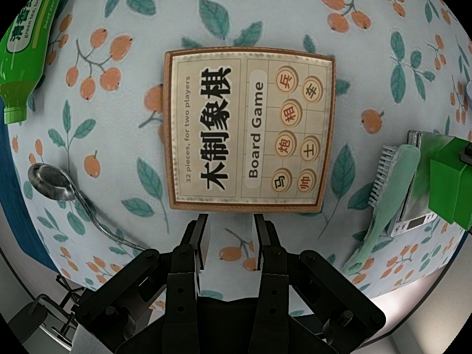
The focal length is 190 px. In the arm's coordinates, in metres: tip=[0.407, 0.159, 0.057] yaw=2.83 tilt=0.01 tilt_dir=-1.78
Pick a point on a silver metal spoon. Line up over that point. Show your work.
Silver metal spoon: at (61, 185)
Spot straight below the gripper: (231, 213)
Error right in the image ≈ -0.183 m
Error up in the image ≈ 0.025 m
Image right, in the arm's axes = (cos(yaw), sin(yaw)) = (cos(2.83), sin(2.83)) = (-0.952, 0.307)
Image up, in the arm's axes = (-sin(yaw), cos(yaw)) = (-0.307, -0.952)
Move = error right · image right + error up · image up = -0.183 · (-0.952, 0.307) + 0.025 · (-0.307, -0.952) = (0.167, -0.080) m
Target = tip + move = (0.407, 0.159) + (0.167, -0.080) = (0.574, 0.079) m
Length of the move = √(0.167² + (-0.080)²) = 0.185 m
Lined up before the move (within 0.02 m)? 0.185 ≥ 0.02, so no
